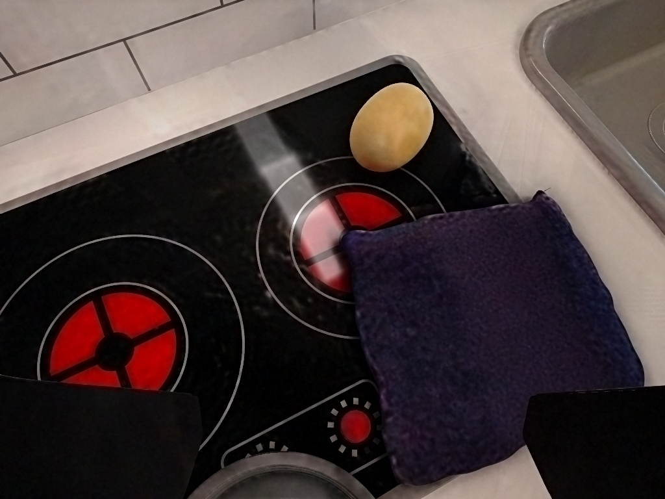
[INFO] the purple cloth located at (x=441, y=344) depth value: 20 centimeters
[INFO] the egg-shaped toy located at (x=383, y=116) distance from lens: 21 centimeters
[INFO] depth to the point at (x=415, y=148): 22 centimeters
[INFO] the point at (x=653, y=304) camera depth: 22 centimeters
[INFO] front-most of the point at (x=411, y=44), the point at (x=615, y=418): the point at (x=615, y=418)
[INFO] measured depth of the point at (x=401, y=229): 22 centimeters
